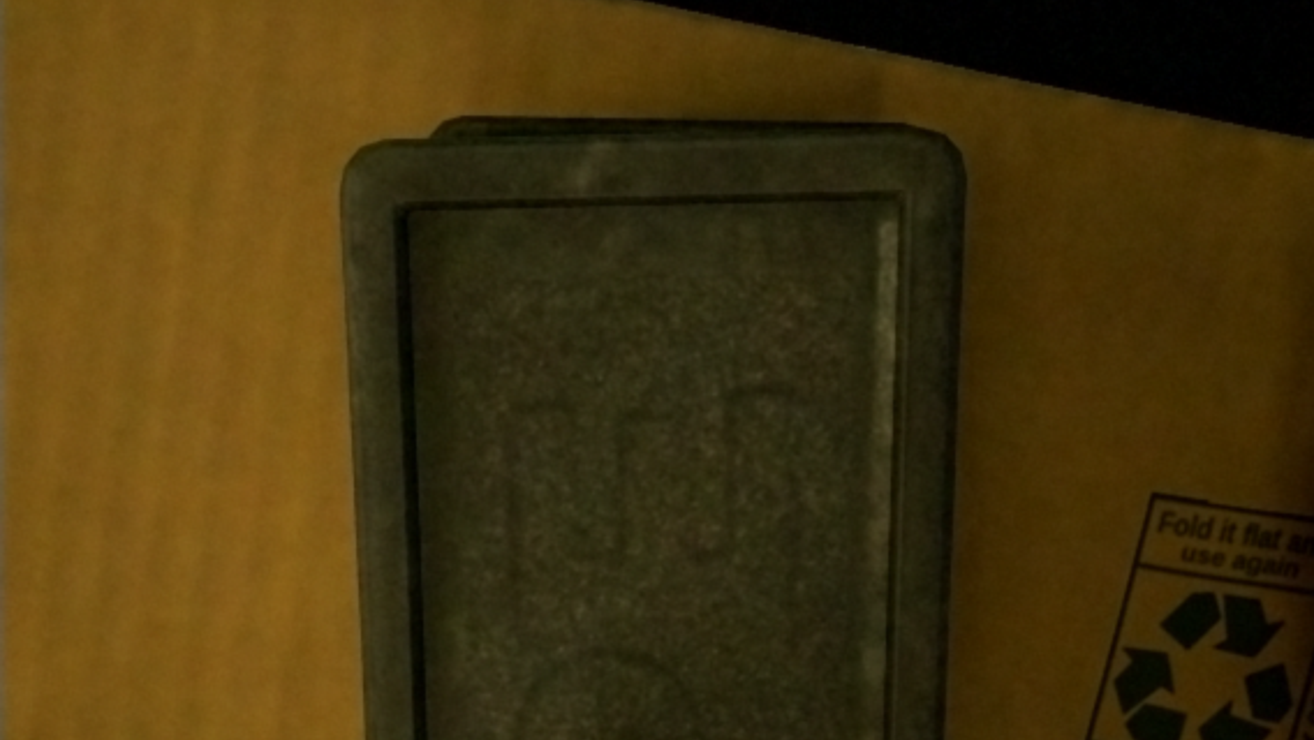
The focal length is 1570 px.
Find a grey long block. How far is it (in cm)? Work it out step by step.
Position in the image: (757, 685)
Opposite edges: (359, 592), (950, 592)
Apparent span = 950 − 359 = 591 px
Actual span ≈ 4.9 cm
Depth = focal length × actual span ÷ apparent span = 1570 × 4.9 ÷ 591 = 13.0 cm
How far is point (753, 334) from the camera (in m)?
0.126
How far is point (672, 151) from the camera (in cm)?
12.2
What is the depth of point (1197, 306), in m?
0.208
